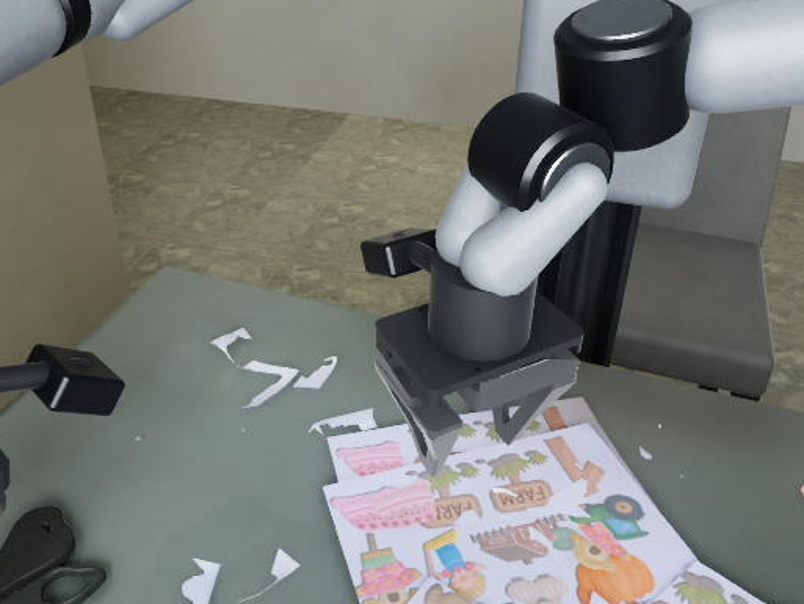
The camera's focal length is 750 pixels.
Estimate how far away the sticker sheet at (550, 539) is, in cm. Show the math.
Physical size ~ 21.0 cm
Opposite edges: (354, 588), (661, 513)
Size in pixels = sqrt((661 - 354)**2 + (588 - 513)**2) = 316 px
Distance from the camera = focal length * physical size / size in pixels = 750 * 21.0 / 316 = 49.8 cm
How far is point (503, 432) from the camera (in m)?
0.48
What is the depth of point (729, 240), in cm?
142.4
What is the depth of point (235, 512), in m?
0.52
